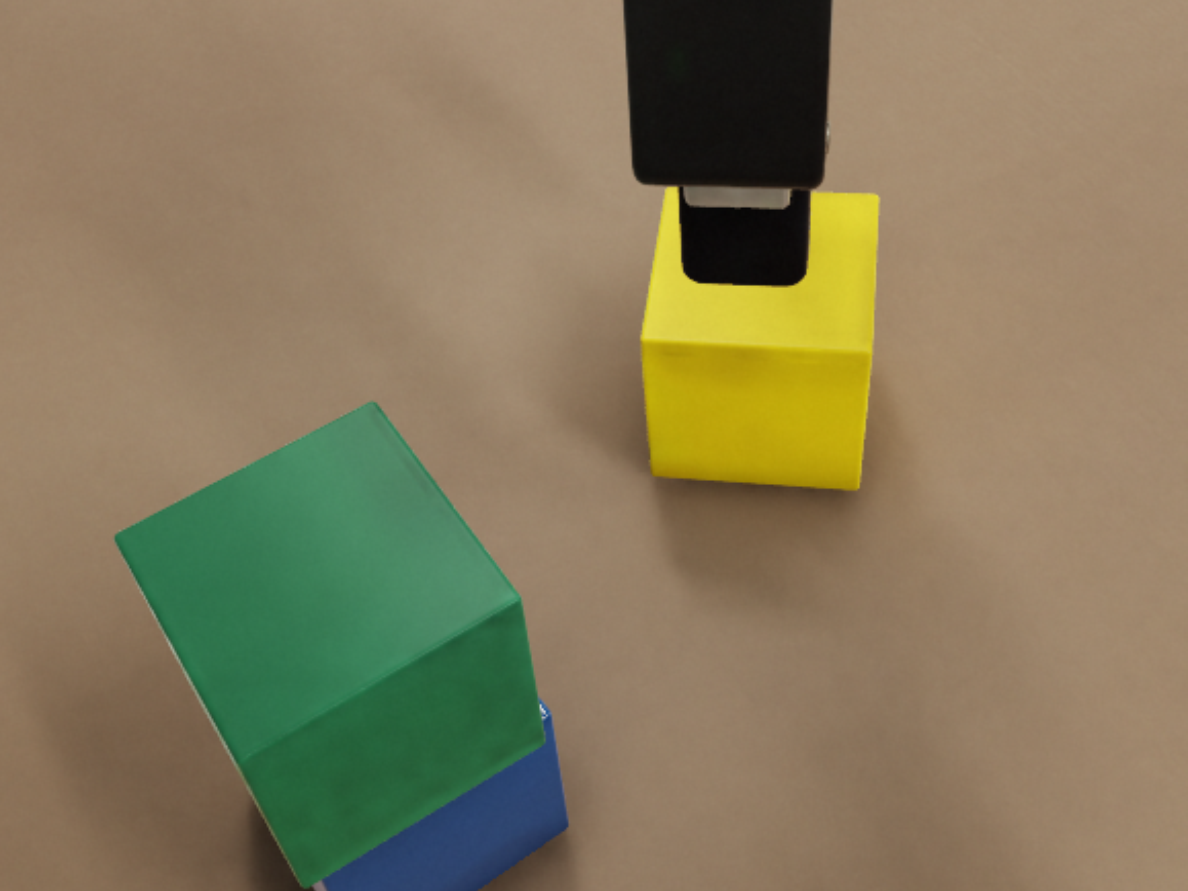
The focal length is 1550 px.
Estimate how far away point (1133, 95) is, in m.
0.433
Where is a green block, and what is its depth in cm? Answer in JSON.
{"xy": [321, 623], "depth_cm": 23.3}
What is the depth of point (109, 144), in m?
0.465
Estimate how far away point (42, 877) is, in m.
0.318
